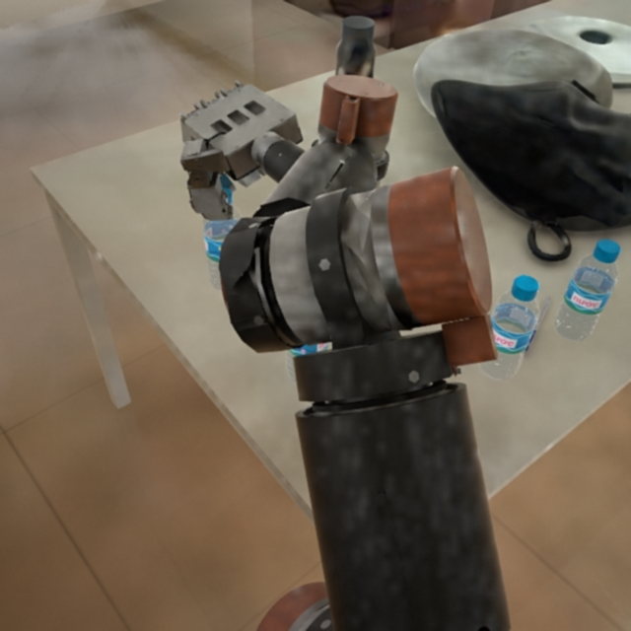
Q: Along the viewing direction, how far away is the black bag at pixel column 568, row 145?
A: around 44.4 inches
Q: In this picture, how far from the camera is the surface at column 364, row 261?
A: around 13.9 inches
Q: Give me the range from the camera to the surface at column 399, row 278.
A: around 13.6 inches
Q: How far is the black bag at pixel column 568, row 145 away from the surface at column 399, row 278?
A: around 36.2 inches
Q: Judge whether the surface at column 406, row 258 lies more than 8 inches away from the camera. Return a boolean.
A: true
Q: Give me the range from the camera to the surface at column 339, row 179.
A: around 19.4 inches
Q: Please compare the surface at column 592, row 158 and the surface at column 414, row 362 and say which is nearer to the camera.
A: the surface at column 414, row 362
